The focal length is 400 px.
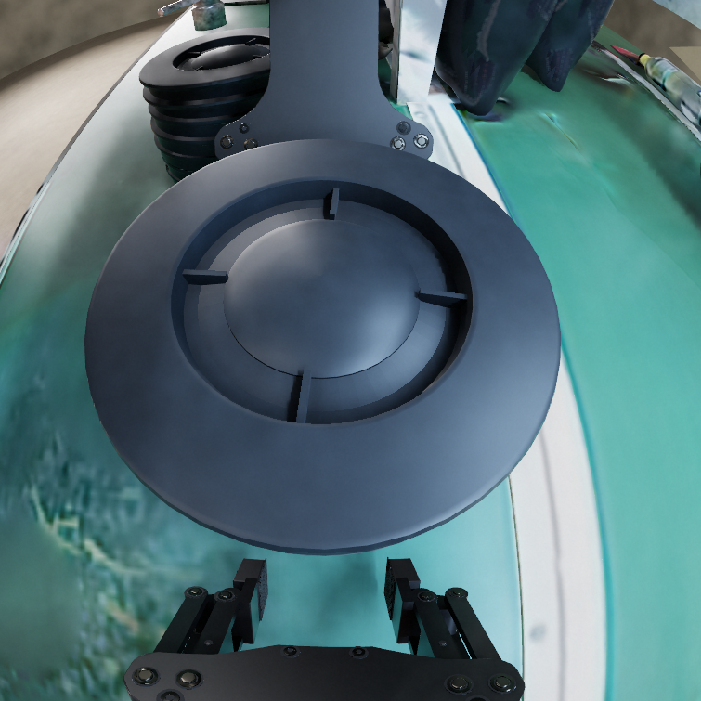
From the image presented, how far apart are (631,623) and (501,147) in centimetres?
35.4

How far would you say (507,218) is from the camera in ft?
0.320

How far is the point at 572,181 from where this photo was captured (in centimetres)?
28.5

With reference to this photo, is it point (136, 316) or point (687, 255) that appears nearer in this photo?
point (136, 316)

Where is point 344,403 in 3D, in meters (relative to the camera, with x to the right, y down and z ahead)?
(-0.001, 0.010, 0.078)

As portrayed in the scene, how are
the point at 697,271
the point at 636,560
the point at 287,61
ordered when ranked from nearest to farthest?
1. the point at 287,61
2. the point at 636,560
3. the point at 697,271

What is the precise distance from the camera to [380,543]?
6.0 centimetres

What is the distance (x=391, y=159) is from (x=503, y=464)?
87 millimetres

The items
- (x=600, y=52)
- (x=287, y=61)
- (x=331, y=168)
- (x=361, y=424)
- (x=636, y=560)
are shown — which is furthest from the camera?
(x=600, y=52)

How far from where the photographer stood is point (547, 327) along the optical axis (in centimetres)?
8.2

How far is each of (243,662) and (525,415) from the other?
3.25 inches

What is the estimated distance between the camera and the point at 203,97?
0.178 metres

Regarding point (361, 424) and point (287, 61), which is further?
point (287, 61)

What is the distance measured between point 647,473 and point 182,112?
0.332 metres

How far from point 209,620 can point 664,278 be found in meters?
0.354

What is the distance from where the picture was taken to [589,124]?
0.353 meters

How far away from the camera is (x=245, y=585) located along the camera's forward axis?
0.356 ft

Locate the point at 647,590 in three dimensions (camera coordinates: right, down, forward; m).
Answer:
(0.160, 0.121, 0.141)

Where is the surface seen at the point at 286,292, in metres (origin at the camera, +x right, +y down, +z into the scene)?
(-0.014, -0.013, 0.084)

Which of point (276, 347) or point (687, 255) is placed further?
point (687, 255)

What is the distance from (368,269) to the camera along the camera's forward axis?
8.8 cm

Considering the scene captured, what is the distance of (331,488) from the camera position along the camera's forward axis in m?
0.064

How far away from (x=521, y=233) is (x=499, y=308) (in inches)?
1.10
